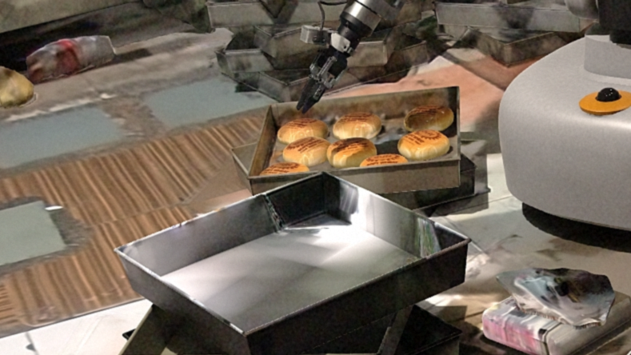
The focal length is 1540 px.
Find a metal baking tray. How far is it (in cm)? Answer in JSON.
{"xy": [278, 241], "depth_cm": 254.6}
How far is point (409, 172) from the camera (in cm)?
286.2
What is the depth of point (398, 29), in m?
3.753
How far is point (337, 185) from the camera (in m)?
2.576
